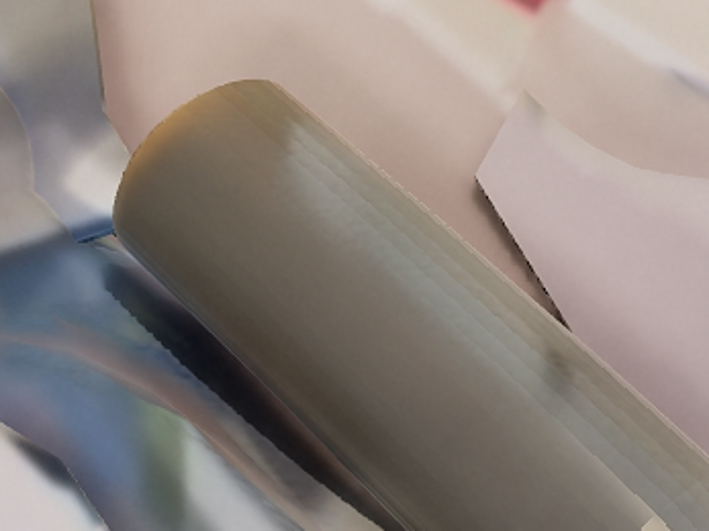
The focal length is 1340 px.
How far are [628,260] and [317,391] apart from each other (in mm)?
89

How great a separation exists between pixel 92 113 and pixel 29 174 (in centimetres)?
2.8

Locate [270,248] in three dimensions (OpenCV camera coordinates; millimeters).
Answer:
(-19, -4, 311)

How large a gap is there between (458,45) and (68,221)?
4.78 inches

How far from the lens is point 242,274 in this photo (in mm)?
314

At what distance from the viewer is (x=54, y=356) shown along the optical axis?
0.317 meters

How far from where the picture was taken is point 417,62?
37.9 centimetres

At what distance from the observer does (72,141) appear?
15.82 inches

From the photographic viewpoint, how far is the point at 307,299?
305 millimetres

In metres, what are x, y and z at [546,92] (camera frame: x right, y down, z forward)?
(0.052, -0.046, 0.355)

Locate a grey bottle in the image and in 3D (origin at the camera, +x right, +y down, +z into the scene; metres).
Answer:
(291, 235), at (-0.015, -0.007, 0.310)

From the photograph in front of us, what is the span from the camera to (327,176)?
0.318 metres

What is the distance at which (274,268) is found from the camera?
31.0 cm

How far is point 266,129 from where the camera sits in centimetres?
32.5
